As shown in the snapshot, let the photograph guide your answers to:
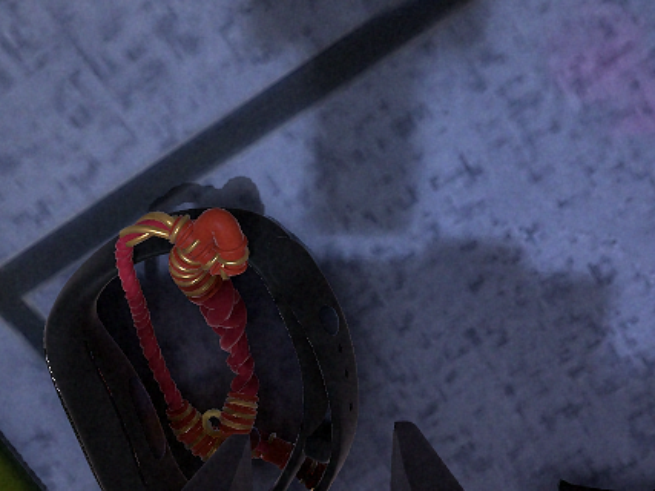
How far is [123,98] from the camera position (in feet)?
0.44

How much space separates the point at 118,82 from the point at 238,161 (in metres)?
0.03

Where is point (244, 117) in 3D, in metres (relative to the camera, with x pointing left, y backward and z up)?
(0.016, -0.137, 0.025)

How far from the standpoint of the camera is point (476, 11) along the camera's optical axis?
0.421ft

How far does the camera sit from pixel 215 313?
0.13 metres

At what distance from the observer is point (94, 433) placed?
134 millimetres

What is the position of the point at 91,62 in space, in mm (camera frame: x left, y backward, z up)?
(44, -133, 34)

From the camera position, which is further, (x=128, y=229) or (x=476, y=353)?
(x=476, y=353)

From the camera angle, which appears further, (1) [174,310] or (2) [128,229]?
(1) [174,310]

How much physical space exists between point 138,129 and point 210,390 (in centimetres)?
5.6

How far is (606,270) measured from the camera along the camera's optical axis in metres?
0.14

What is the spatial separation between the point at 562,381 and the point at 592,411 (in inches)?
0.41

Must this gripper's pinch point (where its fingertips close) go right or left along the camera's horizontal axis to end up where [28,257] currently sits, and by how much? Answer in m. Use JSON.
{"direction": "left", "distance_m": 0.059}

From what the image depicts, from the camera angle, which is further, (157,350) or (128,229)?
(157,350)

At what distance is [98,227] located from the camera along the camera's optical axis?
14.3cm

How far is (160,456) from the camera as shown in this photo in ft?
0.47

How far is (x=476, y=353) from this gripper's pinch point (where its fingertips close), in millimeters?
49

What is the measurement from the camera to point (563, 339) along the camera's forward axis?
0.15m

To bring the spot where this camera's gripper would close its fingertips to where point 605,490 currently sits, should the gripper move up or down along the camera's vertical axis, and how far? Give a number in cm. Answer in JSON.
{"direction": "down", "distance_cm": 1.9}

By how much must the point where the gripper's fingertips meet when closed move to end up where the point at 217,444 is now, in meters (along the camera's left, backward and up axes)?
(0.022, -0.034, -0.007)

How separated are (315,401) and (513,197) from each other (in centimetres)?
5.6

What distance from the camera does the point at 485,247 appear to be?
0.14 m

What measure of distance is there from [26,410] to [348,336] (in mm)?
72

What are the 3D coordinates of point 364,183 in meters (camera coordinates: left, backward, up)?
(-0.007, -0.140, 0.012)
